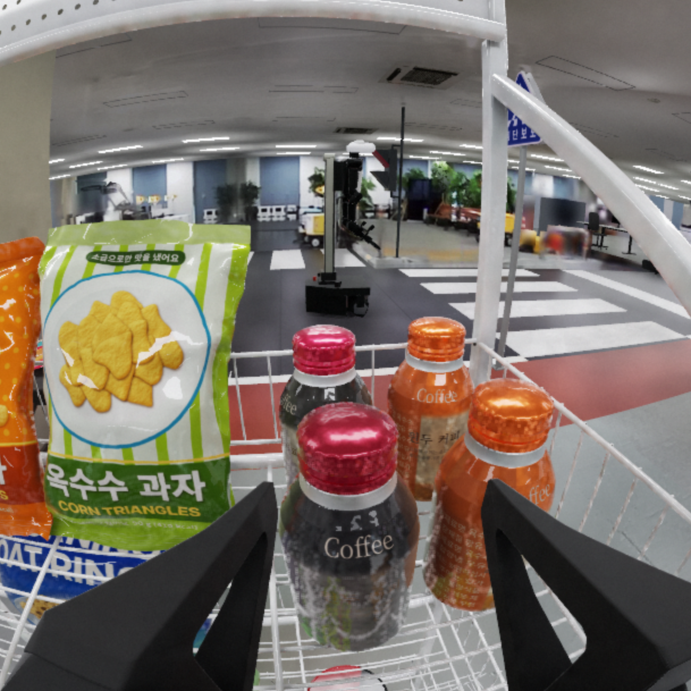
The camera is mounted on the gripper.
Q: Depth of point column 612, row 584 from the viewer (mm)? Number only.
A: 46
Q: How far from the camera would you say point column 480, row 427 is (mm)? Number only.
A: 160
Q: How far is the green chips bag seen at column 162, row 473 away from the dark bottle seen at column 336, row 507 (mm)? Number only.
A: 134
